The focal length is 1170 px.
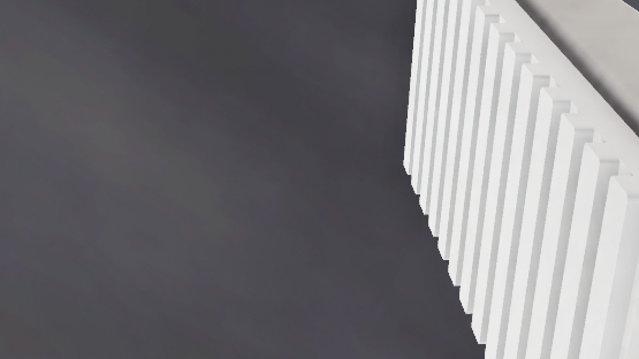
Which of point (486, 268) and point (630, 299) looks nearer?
point (630, 299)

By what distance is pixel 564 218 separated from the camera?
0.216 ft

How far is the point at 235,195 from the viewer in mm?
147

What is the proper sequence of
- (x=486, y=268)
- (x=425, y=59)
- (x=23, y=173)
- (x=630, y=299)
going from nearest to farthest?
(x=630, y=299) < (x=486, y=268) < (x=425, y=59) < (x=23, y=173)

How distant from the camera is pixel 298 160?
0.148 m

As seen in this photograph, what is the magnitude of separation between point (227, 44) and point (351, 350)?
0.140 feet

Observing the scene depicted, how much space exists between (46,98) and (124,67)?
0.034 ft

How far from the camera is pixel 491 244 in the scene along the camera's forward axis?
81 mm

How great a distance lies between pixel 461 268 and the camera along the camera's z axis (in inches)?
3.57

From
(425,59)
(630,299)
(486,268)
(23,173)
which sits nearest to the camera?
(630,299)

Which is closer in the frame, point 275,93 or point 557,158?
point 557,158

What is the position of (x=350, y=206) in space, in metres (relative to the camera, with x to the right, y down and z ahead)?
(0.004, 0.003, 0.150)

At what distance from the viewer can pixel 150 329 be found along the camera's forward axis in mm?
147

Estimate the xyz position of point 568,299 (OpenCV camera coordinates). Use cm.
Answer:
(1.4, 0.7, 6.5)

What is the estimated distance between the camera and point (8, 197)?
14.3 cm

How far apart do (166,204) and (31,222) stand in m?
0.017

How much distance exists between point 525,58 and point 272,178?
0.248 feet

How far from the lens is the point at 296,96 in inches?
5.79

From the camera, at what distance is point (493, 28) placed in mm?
80

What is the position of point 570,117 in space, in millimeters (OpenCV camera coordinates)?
(14, -3, 65)

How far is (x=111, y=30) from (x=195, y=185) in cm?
2.2

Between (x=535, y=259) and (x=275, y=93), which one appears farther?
(x=275, y=93)

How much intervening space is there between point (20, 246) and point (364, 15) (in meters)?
0.052
